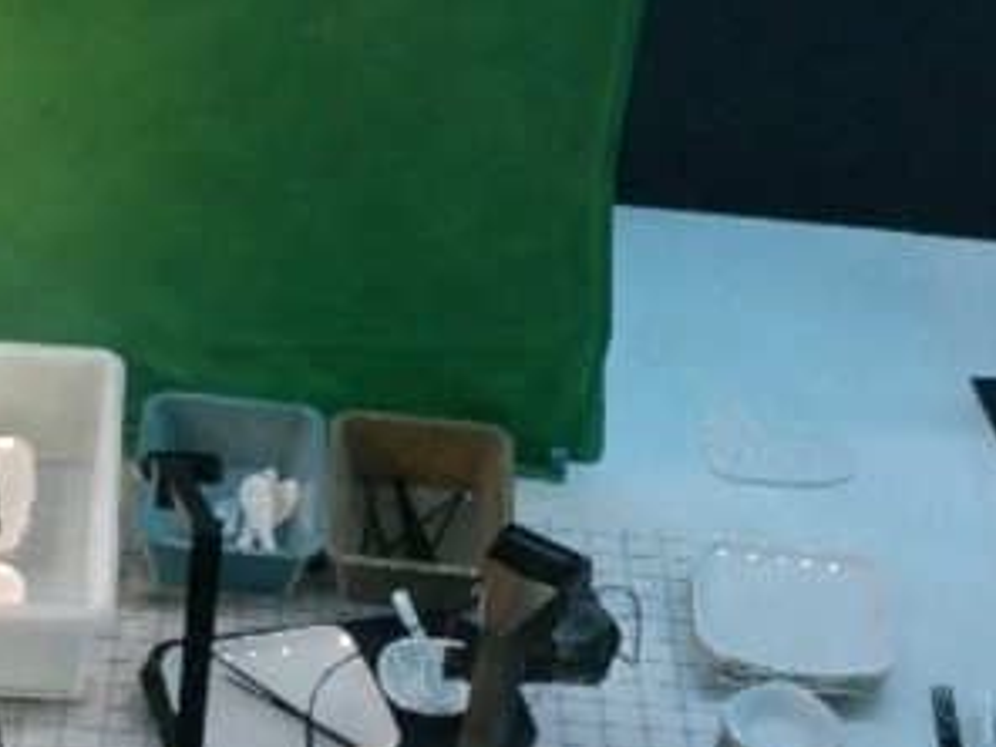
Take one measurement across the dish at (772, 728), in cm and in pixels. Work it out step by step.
Real size ≈ 13.2 cm
Edges: (726, 723), (844, 723)
Size in pixels = 844 - 726 = 118 px
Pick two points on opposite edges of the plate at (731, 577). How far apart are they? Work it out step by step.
Real size ≈ 23.9 cm
Edges: (693, 597), (891, 621)
Size in pixels = √((891 - 693)² + (621 - 597)²) = 199 px
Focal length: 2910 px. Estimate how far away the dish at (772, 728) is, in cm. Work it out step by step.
Distance from the camera = focal length × real size / size in pixels = 2910 × 13.2 / 118 = 325.5 cm
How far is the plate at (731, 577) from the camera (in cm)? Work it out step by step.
Distance from the camera = focal length × real size / size in pixels = 2910 × 23.9 / 199 = 349.5 cm
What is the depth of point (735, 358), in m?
4.020
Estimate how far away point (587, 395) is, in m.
3.700
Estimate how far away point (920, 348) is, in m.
4.082
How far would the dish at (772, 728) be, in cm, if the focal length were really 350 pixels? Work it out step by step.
Distance from the camera = focal length × real size / size in pixels = 350 × 13.2 / 118 = 39.2 cm
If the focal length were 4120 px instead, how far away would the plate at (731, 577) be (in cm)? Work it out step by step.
Distance from the camera = focal length × real size / size in pixels = 4120 × 23.9 / 199 = 494.8 cm
